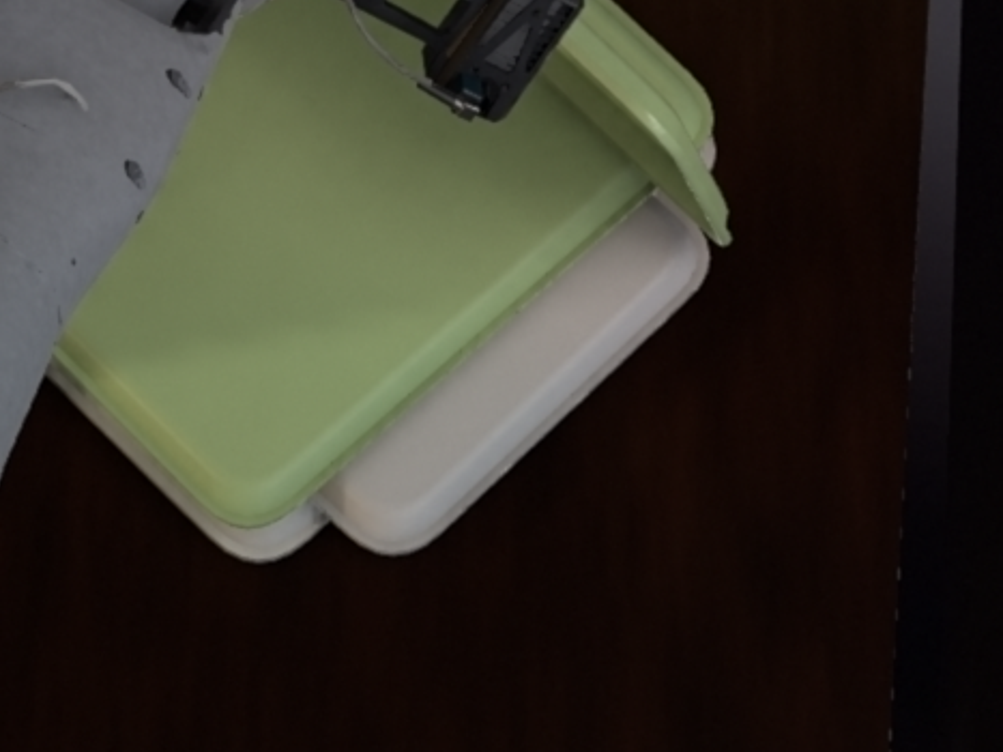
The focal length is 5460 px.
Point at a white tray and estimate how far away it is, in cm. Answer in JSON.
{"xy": [374, 497], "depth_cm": 239.3}
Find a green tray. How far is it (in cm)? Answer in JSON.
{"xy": [593, 84], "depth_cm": 245.1}
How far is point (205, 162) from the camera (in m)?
2.446
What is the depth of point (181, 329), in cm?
240.9
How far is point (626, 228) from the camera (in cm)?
245.6
